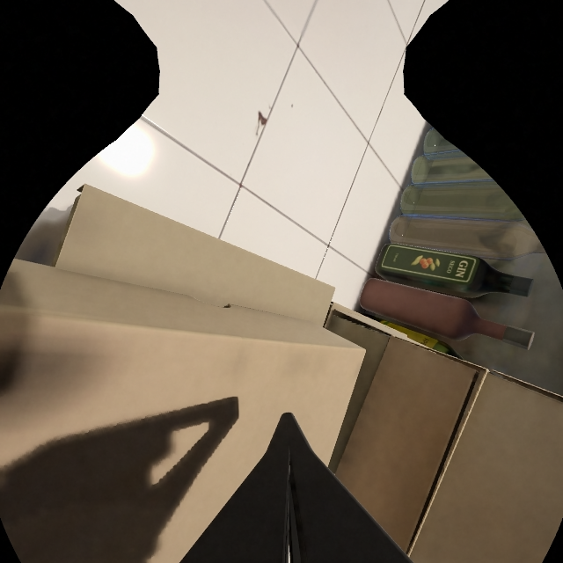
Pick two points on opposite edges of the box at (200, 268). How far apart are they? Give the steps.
True span ≈ 21.6 cm
Edges: (66, 224), (328, 311)
Span in pixels = √((328 − 66)² + (311 − 224)²) = 276 px
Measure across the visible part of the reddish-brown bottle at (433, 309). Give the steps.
True span ≈ 7.2 cm
Edges: (427, 331), (439, 293)
Span in pixels = √((439 − 427)² + (331 − 293)²) = 40 px
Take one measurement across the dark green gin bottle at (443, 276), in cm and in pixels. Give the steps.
True span ≈ 7.6 cm
Edges: (441, 291), (449, 251)
Span in pixels = √((449 − 441)² + (291 − 251)²) = 41 px
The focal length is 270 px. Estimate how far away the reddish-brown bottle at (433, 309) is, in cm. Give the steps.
Distance from the camera = focal length × true span ÷ span in pixels = 270 × 7.2 ÷ 40 = 48.6 cm
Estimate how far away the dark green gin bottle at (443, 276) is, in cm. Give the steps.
Distance from the camera = focal length × true span ÷ span in pixels = 270 × 7.6 ÷ 41 = 50.0 cm
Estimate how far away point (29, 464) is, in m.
0.09
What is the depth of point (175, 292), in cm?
17.9
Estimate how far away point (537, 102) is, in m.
0.01
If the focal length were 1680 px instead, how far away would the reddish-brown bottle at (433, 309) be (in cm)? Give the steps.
Distance from the camera = focal length × true span ÷ span in pixels = 1680 × 7.2 ÷ 40 = 302.4 cm
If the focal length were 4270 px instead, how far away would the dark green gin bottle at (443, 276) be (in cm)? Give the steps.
Distance from the camera = focal length × true span ÷ span in pixels = 4270 × 7.6 ÷ 41 = 791.5 cm
